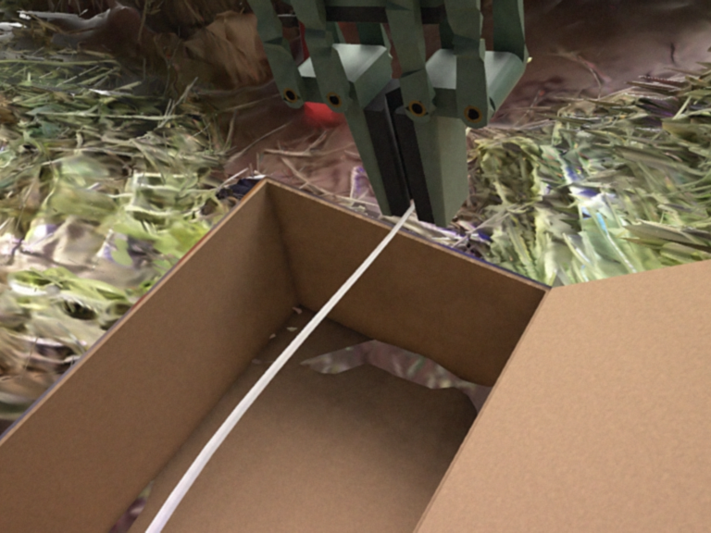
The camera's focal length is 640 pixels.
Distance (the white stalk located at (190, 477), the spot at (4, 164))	0.827 m
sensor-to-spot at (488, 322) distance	0.643 m
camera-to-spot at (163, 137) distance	0.995 m
